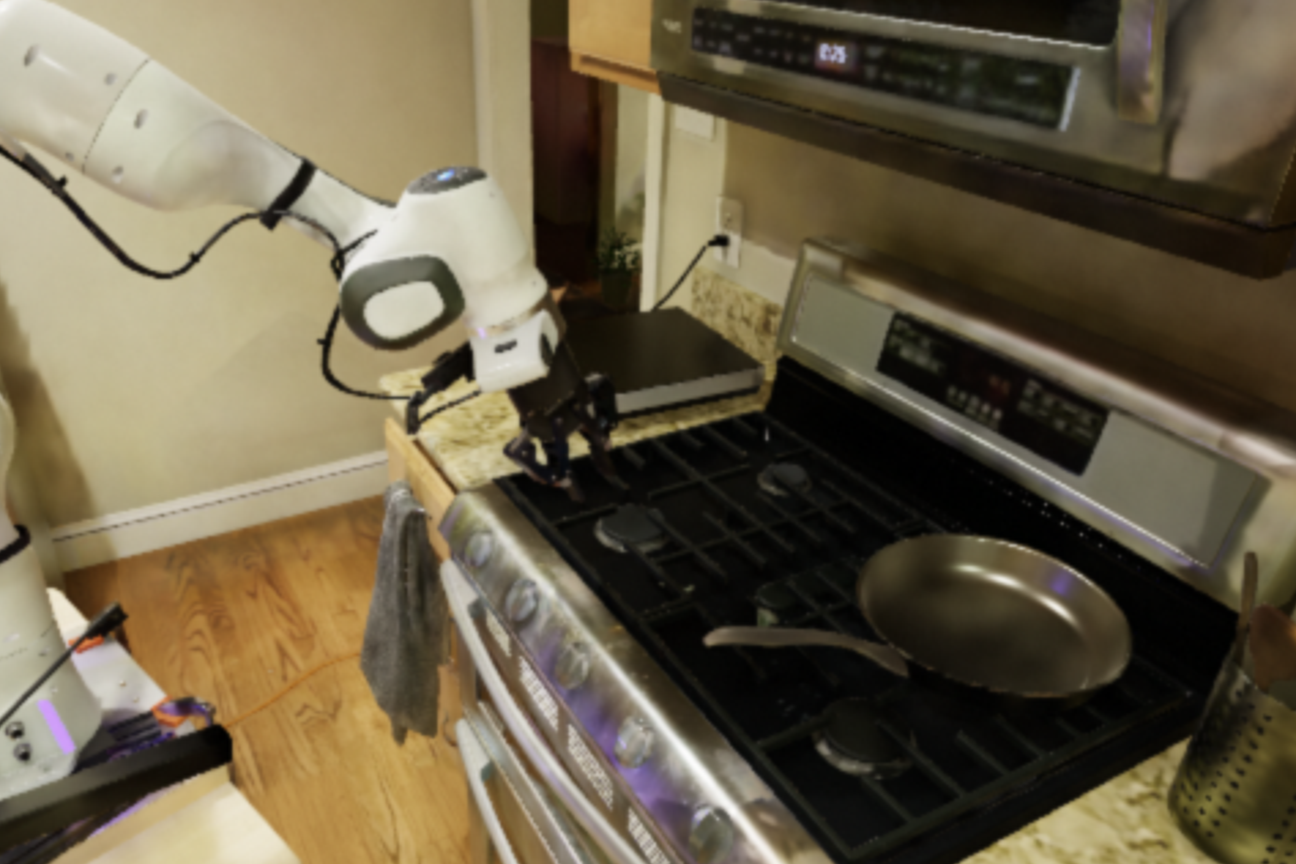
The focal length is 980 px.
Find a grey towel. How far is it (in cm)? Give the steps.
Location: (414, 616)
Edges: (369, 608), (451, 619)
Size in the image = sqrt((451 - 369)^2 + (619 - 608)^2) = 83 px
True size ≈ 14.4 cm
Depth = focal length * true size / size in the image = 980 * 14.4 / 83 = 170.0 cm
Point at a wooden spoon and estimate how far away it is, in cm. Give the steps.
Location: (1294, 660)
Edges: (1259, 604), (1292, 680)
Size in the image = sqrt((1292 - 1259)^2 + (680 - 604)^2) = 83 px
True size ≈ 6.1 cm
Depth = focal length * true size / size in the image = 980 * 6.1 / 83 = 72.0 cm
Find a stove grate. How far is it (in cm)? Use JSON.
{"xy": [1111, 728], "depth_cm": 93.5}
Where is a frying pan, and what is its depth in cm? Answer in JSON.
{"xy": [958, 589], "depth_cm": 112.2}
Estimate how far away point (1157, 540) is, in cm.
100.0
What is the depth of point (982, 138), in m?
0.793
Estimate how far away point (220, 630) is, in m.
2.573
